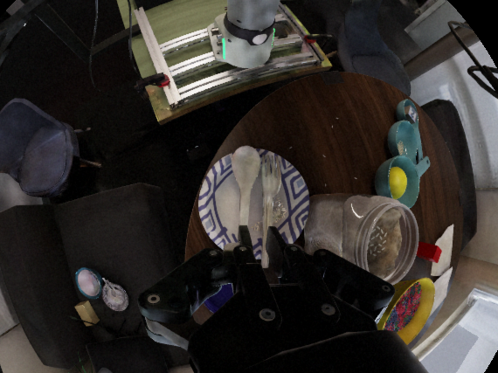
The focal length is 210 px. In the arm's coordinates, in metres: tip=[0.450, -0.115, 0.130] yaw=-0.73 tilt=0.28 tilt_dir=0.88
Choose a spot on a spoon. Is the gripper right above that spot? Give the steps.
Spoon: pixel (247, 157)
Spot straight below the gripper: (244, 223)
Offset right in the picture ≈ 0.000 m
Offset up in the picture ≈ 0.085 m
Picture right, in the arm's axes = (cos(yaw), sin(yaw)) = (cos(-0.73), sin(-0.73)) = (0.745, -0.667)
Picture up, in the arm's axes = (-sin(yaw), cos(yaw)) = (0.667, 0.745)
Move = offset right · picture right + offset up · picture up = 0.000 · (0.745, -0.667) + 0.085 · (0.667, 0.745) = (0.057, 0.063) m
New position = tip + move = (0.450, -0.115) + (0.057, 0.063) = (0.507, -0.052) m
Length of the move = √(0.057² + 0.063²) = 0.085 m
Lined up (within 0.02 m)? 0.085 ≥ 0.02, so no
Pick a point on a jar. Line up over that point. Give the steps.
Jar: pixel (354, 224)
Spot straight below the gripper: (244, 223)
Offset right in the picture ≈ 0.101 m
Offset up in the picture ≈ 0.012 m
Picture right, in the arm's axes = (cos(yaw), sin(yaw)) = (cos(-0.73), sin(-0.73)) = (0.745, -0.667)
Picture up, in the arm's axes = (-sin(yaw), cos(yaw)) = (0.667, 0.745)
Move = offset right · picture right + offset up · picture up = 0.101 · (0.745, -0.667) + 0.012 · (0.667, 0.745) = (0.083, -0.058) m
New position = tip + move = (0.450, -0.115) + (0.083, -0.058) = (0.533, -0.173) m
Length of the move = √(0.083² + (-0.058)²) = 0.101 m
Lined up before the move (within 0.02 m)? 0.101 ≥ 0.02, so no
